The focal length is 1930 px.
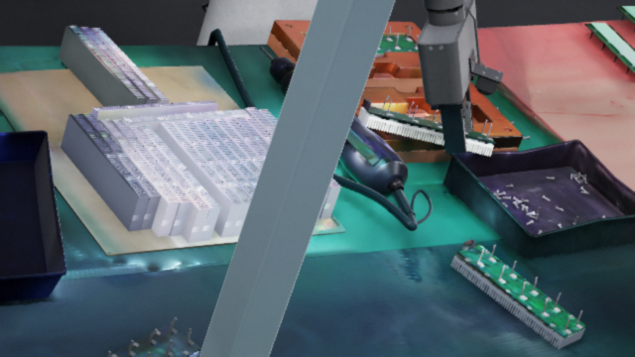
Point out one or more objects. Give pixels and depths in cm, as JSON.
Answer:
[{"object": "green circuit board", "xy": [381, 121], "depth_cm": 231.7}, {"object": "stacked heatsink", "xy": [196, 210], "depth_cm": 205.8}, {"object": "dark screw tray", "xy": [543, 161], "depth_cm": 245.1}]

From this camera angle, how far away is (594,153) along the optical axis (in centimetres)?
252.1

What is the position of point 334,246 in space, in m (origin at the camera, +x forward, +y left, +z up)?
(2.166, -0.019, -0.076)

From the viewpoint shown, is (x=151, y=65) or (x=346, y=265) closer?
(x=346, y=265)

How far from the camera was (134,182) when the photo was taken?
2.062 meters

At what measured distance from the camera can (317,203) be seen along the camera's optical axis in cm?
137.0

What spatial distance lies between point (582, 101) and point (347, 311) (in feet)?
2.313

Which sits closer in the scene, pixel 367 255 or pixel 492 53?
pixel 367 255

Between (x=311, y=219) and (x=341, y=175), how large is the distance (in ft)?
3.052

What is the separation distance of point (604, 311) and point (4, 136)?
27.95 inches

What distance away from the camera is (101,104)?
227.0cm

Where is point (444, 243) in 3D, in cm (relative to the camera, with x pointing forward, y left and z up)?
(224.2, -14.8, -7.5)

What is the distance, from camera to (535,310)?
84.17 inches

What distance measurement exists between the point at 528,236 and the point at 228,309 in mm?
890

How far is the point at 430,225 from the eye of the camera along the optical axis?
2267mm

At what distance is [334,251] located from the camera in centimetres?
215.7

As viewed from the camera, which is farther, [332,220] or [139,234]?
[332,220]

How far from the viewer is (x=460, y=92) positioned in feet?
7.002
